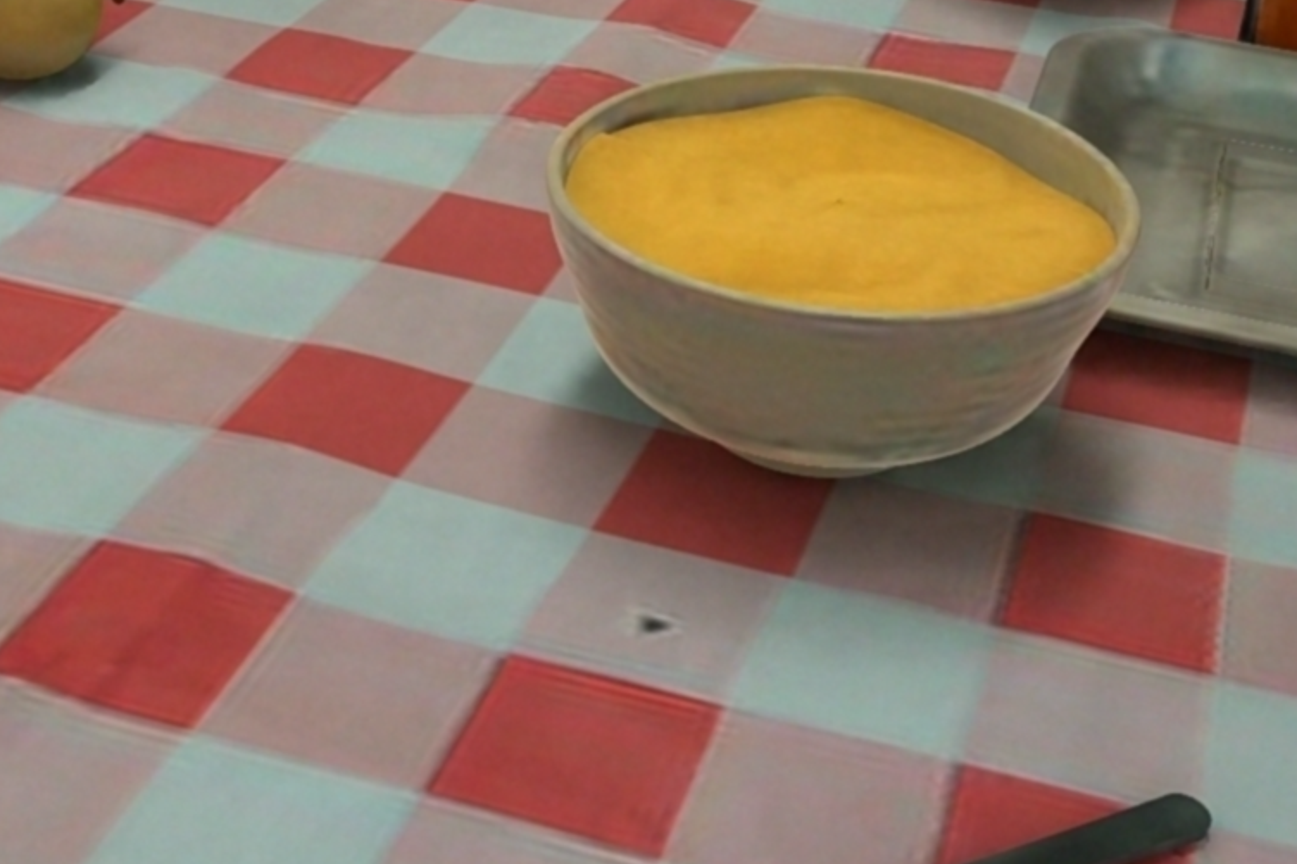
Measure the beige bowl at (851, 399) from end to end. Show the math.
True size ≈ 10.4 cm
Edges: (567, 270), (1127, 270)
Size in pixels = 1127 - 567 = 560 px
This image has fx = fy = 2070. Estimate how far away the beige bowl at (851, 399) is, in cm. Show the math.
Depth = focal length · true size / size in pixels = 2070 · 10.4 / 560 = 38.4 cm
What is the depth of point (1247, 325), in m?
0.457
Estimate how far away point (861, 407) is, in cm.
37.8
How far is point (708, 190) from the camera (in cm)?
42.2
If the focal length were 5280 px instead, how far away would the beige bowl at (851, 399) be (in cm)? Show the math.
Depth = focal length · true size / size in pixels = 5280 · 10.4 / 560 = 98.1 cm
